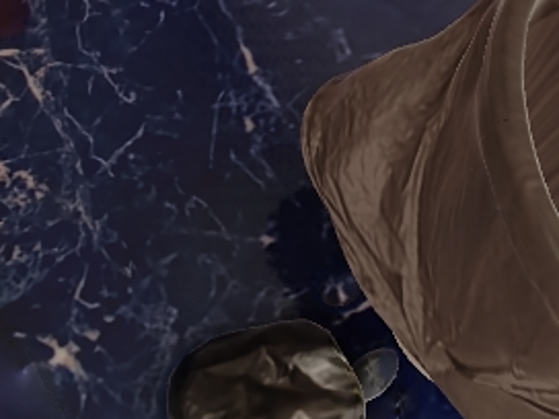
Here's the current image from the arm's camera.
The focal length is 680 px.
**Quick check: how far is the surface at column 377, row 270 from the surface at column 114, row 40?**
26.3 centimeters

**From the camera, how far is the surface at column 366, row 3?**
50.7 centimeters

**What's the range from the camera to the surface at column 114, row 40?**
47.2 centimeters

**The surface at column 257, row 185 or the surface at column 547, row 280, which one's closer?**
the surface at column 547, row 280

